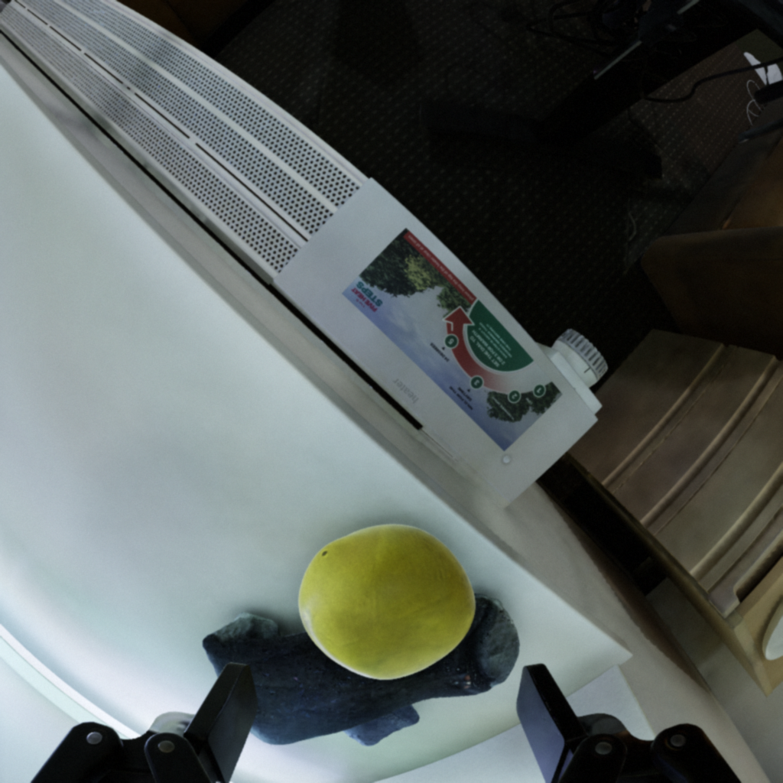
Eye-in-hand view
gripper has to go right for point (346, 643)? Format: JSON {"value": false}
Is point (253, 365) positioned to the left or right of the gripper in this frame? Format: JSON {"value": "left"}
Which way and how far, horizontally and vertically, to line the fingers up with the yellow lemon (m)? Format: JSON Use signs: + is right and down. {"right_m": 0.005, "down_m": -0.022}
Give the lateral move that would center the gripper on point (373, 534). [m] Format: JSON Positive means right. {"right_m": -0.006}
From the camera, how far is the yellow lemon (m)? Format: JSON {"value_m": 0.130}
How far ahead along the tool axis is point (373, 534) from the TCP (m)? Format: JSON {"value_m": 0.038}
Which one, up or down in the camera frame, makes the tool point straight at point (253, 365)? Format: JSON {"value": "up"}
